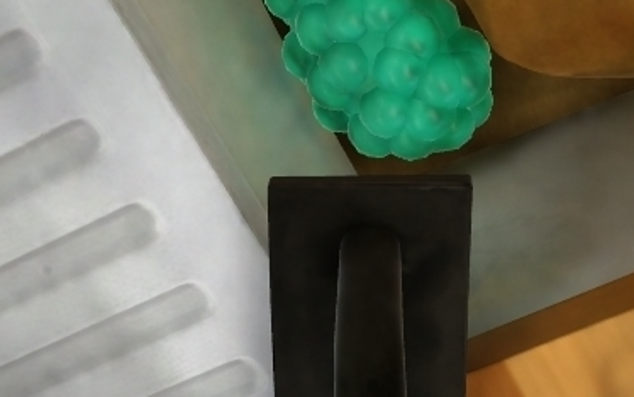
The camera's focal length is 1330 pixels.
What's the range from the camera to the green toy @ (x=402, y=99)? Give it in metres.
I'd estimate 0.293 metres.
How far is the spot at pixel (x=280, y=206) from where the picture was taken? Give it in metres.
Close to 0.224 metres.
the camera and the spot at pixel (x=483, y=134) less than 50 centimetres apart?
yep
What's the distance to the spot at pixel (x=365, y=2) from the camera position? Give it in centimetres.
Approximately 29.0 centimetres.
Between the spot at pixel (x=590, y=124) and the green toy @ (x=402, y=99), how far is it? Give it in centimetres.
My estimate is 4.7 centimetres.
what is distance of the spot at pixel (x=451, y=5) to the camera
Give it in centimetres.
Estimated at 29.5 centimetres.
